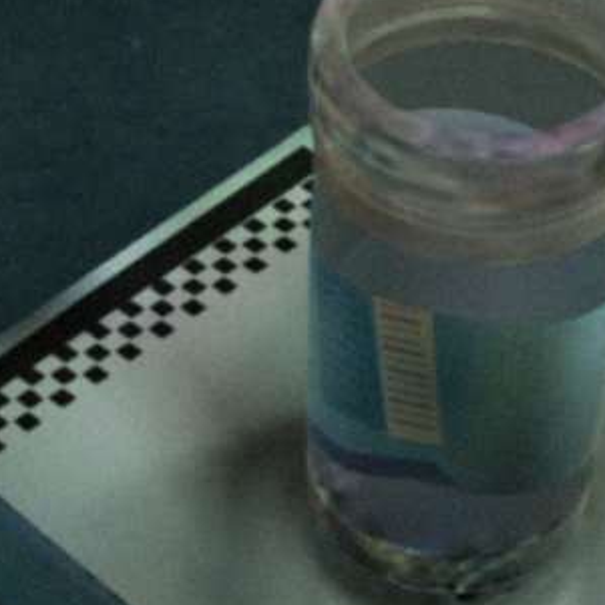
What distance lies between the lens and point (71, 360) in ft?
1.367

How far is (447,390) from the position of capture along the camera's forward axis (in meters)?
0.333

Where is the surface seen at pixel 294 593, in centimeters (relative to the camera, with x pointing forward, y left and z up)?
(37.7, 0.1, -5.4)

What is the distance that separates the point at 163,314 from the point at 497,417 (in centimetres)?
10.8

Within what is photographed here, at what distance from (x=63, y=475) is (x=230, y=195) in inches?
3.31

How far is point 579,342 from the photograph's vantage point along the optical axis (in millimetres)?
332

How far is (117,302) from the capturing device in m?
0.428

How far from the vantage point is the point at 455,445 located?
0.343 meters

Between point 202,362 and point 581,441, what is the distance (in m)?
0.092

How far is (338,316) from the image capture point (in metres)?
0.336

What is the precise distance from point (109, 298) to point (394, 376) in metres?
0.110

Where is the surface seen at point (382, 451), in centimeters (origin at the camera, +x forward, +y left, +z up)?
(35.0, -1.4, -2.6)

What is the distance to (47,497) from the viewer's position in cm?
39.3

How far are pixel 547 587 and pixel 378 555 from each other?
0.033 m

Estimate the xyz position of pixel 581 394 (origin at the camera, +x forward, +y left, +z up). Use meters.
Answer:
(0.345, -0.047, -0.016)

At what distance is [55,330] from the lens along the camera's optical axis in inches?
16.63

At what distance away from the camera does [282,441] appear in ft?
1.319
